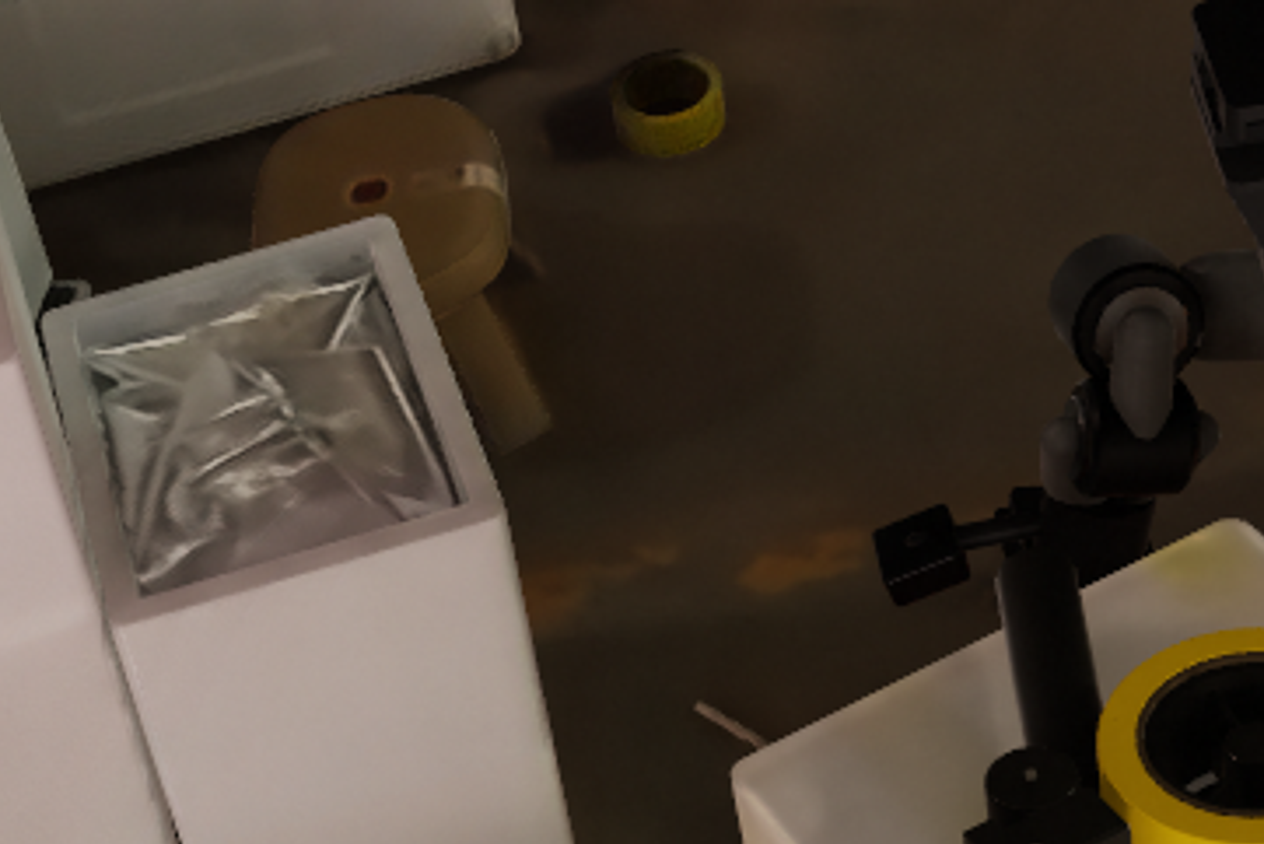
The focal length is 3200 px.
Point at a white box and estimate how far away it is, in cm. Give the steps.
Pixel: (449, 684)
Edge pixels: (220, 263), (374, 801)
Apparent size = √((374 − 220)² + (801 − 263)²) = 560 px
True size ≈ 39.8 cm
Distance from the camera = focal length × true size / apparent size = 3200 × 39.8 / 560 = 227.4 cm
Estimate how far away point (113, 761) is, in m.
2.076
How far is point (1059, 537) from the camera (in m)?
1.611
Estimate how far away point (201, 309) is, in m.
2.230
